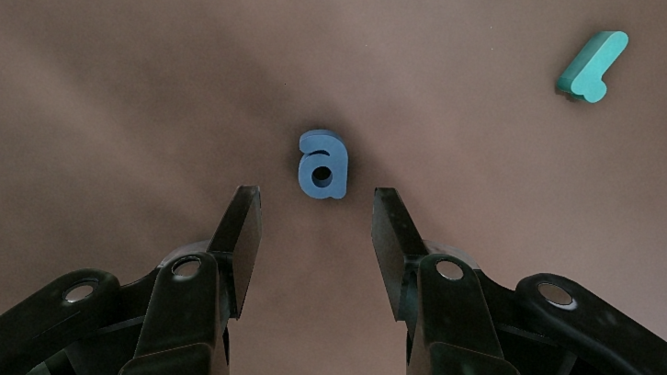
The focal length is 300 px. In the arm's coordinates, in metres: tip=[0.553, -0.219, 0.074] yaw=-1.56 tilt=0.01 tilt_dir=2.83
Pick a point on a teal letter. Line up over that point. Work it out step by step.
Teal letter: pixel (575, 75)
Going straight down, the gripper lands at: (318, 164)
Error right in the image: about 0.105 m
Error up in the image: about 0.044 m
Image right, in the arm's axes = (cos(yaw), sin(yaw)) = (cos(-1.56), sin(-1.56)) = (0.011, -1.000)
Image up, in the arm's axes = (-sin(yaw), cos(yaw)) = (1.000, 0.011)
Move = error right * image right + error up * image up = 0.105 * (0.011, -1.000) + 0.044 * (1.000, 0.011) = (0.045, -0.105) m
Goal = tip + move = (0.553, -0.219) + (0.045, -0.105) = (0.598, -0.324) m
Length of the move = sqrt(0.045^2 + (-0.105)^2) = 0.114 m
Already lined up (within 0.02 m)? 0.114 >= 0.02, so no
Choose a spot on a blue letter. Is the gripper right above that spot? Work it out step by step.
Blue letter: pixel (322, 141)
Going straight down, the gripper lands at: (318, 164)
Error right in the image: about 0.001 m
Error up in the image: about 0.016 m
Image right, in the arm's axes = (cos(yaw), sin(yaw)) = (cos(-1.56), sin(-1.56)) = (0.011, -1.000)
Image up, in the arm's axes = (-sin(yaw), cos(yaw)) = (1.000, 0.011)
Move = error right * image right + error up * image up = 0.001 * (0.011, -1.000) + 0.016 * (1.000, 0.011) = (0.016, -0.001) m
Goal = tip + move = (0.553, -0.219) + (0.016, -0.001) = (0.569, -0.220) m
Length of the move = sqrt(0.016^2 + (-0.001)^2) = 0.016 m
Lined up (within 0.02 m)? 0.016 < 0.02, so yes
